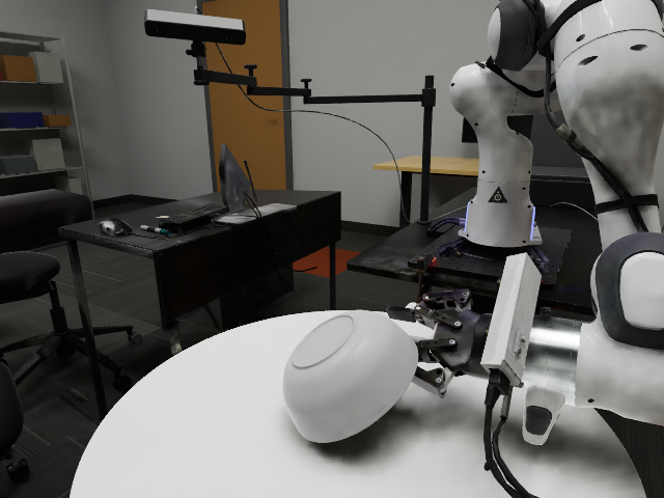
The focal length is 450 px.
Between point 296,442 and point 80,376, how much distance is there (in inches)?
71.69

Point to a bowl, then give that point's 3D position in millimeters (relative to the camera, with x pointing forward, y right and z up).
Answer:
[369,346], at (467, 40, -102)

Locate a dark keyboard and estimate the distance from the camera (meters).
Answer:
(172,224), 1.306 meters

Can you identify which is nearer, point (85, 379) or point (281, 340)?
point (281, 340)

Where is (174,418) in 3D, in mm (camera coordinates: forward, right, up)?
(540, -191, -206)

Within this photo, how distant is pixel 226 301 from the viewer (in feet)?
7.597

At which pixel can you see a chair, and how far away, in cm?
(29, 282), 172.0 cm

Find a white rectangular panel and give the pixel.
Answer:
(267, 211)

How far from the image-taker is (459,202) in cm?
169.5

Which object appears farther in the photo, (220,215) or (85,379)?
(85,379)

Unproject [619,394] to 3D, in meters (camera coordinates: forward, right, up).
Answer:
(0.408, 0.264, -0.134)

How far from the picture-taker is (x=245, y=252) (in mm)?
1469

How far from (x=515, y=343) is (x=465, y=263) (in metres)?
0.617

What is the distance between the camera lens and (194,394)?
586 millimetres

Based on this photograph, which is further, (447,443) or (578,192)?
(578,192)

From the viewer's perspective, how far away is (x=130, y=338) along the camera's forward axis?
218.6cm

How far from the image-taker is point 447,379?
494 millimetres

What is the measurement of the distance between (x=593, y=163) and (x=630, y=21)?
0.148m

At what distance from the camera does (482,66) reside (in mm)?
900

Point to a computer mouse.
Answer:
(109,224)

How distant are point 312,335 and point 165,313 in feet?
2.620

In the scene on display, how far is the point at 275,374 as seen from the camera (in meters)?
0.631
